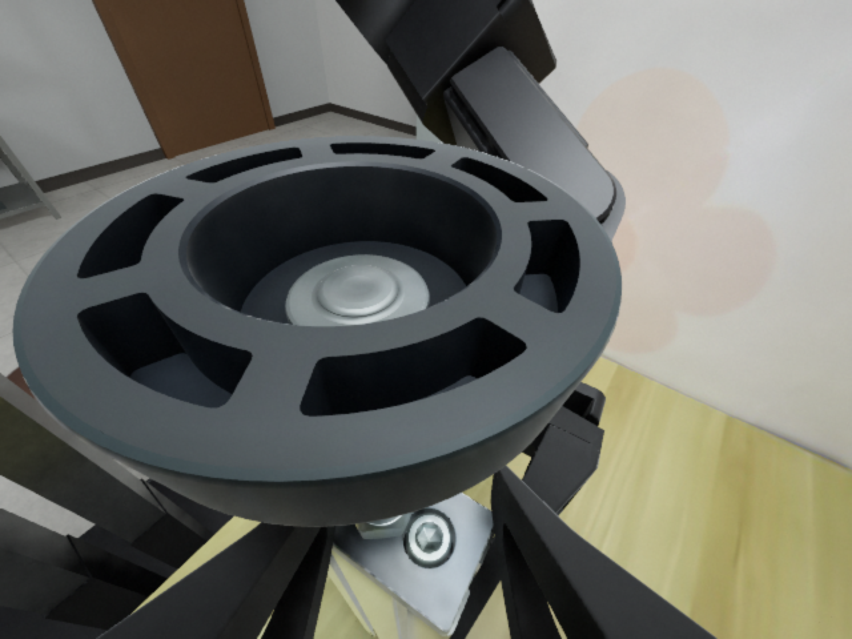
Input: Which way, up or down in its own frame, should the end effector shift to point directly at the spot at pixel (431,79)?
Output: Go up.
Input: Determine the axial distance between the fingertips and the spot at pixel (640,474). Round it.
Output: 25 centimetres.
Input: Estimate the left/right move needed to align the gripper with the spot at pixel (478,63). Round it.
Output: 4 centimetres to the right, more or less.
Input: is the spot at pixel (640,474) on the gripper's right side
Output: yes
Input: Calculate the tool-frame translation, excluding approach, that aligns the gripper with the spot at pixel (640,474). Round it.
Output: Shift 26 centimetres to the right and 24 centimetres down.
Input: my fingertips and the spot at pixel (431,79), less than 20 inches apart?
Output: yes
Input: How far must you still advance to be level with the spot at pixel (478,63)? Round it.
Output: Roughly 22 centimetres ahead of the tips.
